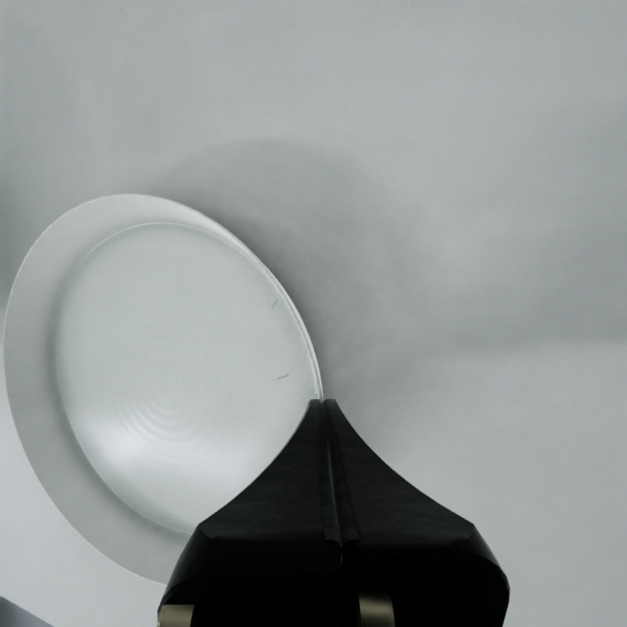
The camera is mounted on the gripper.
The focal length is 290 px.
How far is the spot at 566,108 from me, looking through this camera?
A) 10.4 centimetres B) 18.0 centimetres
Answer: A
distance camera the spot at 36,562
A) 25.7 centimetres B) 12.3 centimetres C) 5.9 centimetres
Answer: A
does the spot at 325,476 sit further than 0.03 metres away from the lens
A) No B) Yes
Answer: B
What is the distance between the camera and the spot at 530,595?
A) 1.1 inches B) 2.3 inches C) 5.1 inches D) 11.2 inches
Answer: C
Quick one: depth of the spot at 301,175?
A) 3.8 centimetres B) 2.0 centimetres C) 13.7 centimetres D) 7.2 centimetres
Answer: C
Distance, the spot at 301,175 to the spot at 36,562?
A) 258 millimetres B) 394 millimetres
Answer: B
